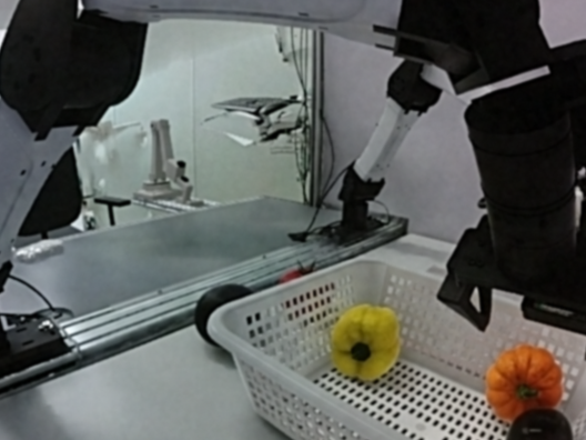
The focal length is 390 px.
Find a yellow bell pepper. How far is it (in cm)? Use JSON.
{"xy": [369, 347], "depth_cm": 38.5}
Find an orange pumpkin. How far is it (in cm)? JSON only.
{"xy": [524, 388], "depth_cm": 28.4}
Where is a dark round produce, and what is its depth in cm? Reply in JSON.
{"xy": [535, 435], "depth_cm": 23.4}
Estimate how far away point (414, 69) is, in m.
0.597
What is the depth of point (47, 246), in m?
0.779
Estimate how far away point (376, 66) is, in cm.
93.8
